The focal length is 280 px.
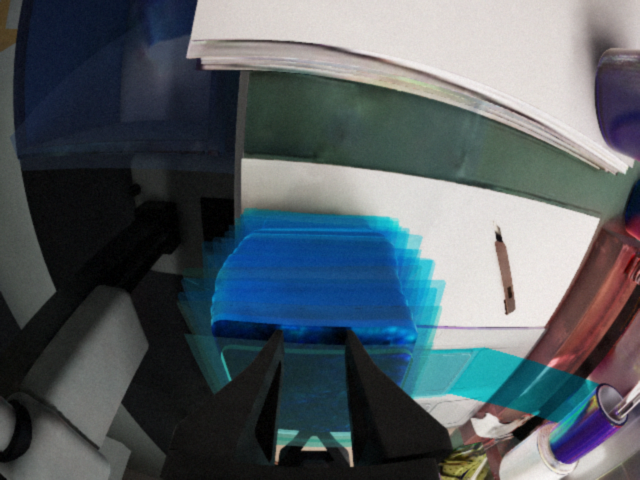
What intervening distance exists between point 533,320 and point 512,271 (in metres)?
0.14

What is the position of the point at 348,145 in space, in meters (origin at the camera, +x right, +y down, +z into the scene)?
(0.026, -0.085, 0.240)

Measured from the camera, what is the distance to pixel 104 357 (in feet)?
1.11

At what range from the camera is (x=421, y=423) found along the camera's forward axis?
0.06 meters

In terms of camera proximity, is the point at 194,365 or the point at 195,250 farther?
the point at 194,365

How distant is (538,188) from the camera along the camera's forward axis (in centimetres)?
25.4

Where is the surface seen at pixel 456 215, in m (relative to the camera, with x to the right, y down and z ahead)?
(0.142, -0.025, 0.266)

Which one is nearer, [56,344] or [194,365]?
[56,344]

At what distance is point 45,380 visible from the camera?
0.721 ft

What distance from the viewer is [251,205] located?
0.26 meters

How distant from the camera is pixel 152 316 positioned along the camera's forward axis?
1.34 meters

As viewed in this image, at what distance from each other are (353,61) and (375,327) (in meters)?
0.18

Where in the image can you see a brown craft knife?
(511,307)

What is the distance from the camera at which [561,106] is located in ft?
0.56

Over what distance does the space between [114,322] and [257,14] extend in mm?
491

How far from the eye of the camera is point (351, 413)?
0.345 ft

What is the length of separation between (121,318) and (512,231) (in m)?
0.62

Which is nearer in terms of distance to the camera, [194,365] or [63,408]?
[63,408]

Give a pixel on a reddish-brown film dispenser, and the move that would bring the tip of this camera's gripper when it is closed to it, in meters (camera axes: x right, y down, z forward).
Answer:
(569,430), offset (0.436, 0.282, 0.129)
